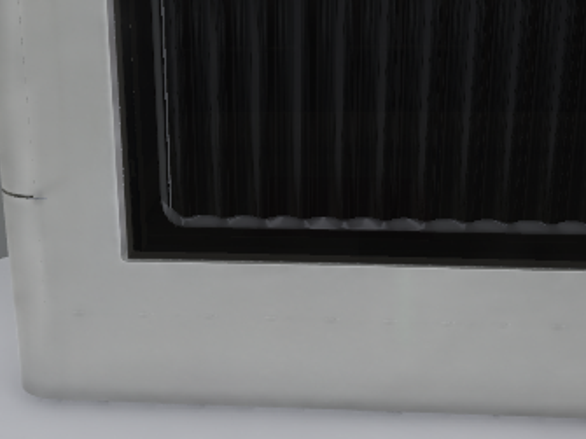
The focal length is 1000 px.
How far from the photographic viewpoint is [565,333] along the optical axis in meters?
0.287

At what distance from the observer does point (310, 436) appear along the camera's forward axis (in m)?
0.285

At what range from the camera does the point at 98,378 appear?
30.0cm

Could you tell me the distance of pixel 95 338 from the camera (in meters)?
0.296

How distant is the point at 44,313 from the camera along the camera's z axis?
0.294 metres

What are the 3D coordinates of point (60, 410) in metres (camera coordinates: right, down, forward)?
(-0.071, 0.058, 0.298)

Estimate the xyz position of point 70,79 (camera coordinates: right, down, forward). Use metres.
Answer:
(-0.061, -0.039, 0.273)

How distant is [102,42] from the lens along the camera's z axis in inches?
10.61

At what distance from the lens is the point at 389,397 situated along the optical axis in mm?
296

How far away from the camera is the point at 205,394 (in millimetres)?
299

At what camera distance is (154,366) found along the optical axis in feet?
0.976
